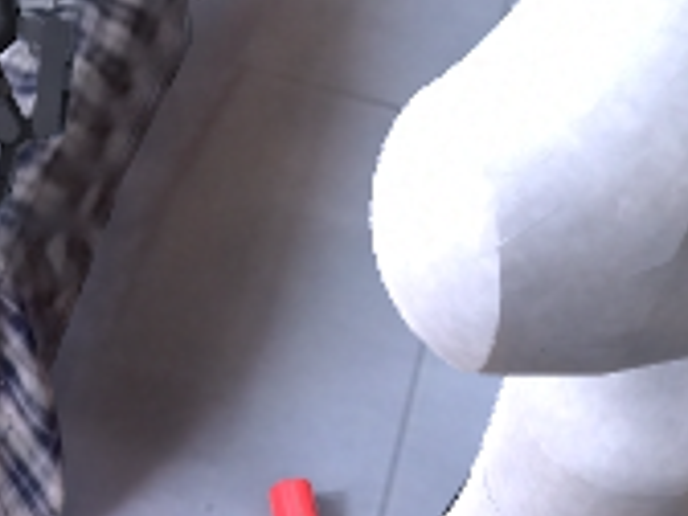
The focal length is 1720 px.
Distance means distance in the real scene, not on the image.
**How far does the point at (247, 317) sit from the point at (423, 30)?**
44 cm

**The point at (313, 399) and the point at (423, 30): which of them is farther from the lens?**
the point at (423, 30)

**Say the depth of the point at (247, 317).**
158 cm

**Estimate the camera's range to the point at (374, 419).**
153 cm

**Quick one: depth of the point at (358, 104)?**
177 cm

